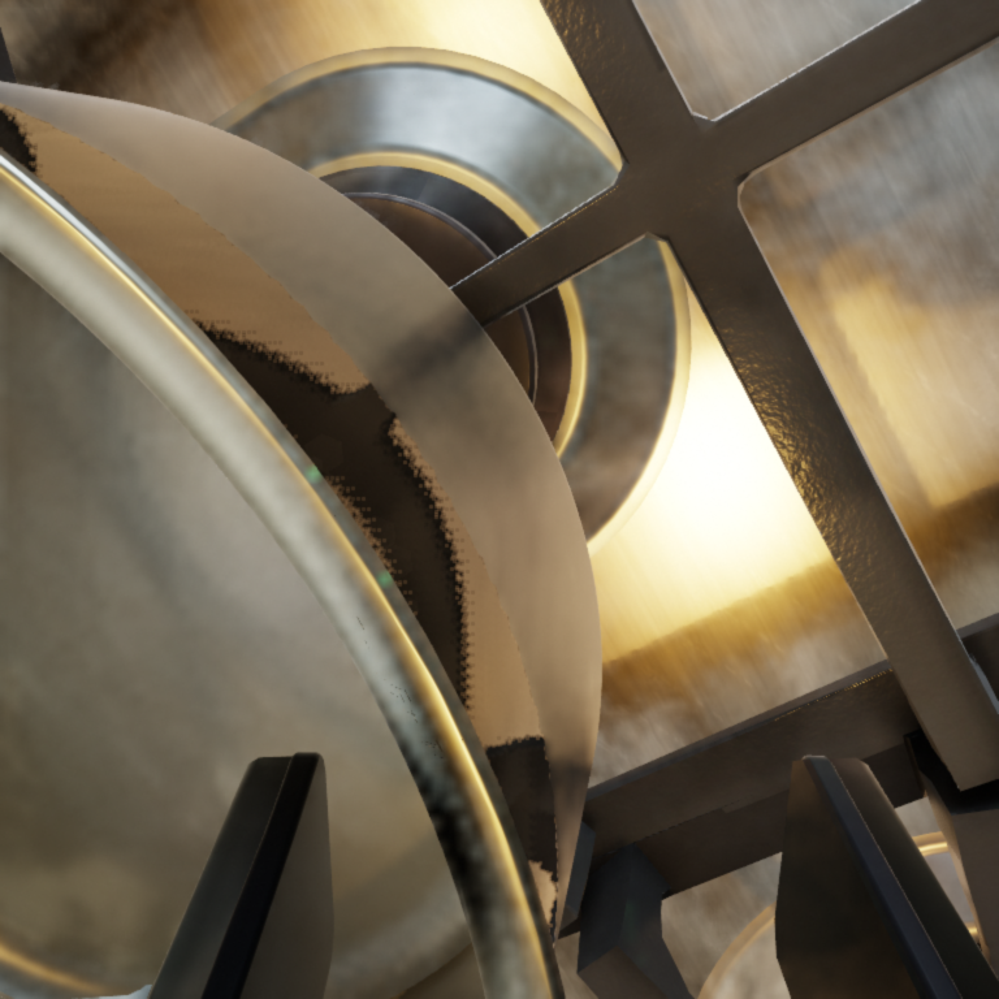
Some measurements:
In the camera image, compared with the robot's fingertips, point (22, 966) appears lower.
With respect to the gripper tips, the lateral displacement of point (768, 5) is 5 cm right.
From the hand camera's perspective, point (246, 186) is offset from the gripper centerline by 6 cm up.
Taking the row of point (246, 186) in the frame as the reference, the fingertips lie below it.
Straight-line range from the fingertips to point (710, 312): 9 cm.
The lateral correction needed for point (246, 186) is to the left.
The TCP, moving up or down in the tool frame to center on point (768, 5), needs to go 9 cm up.
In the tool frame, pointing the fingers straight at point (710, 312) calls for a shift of 3 cm right and 4 cm up.
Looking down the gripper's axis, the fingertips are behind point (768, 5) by 15 cm.
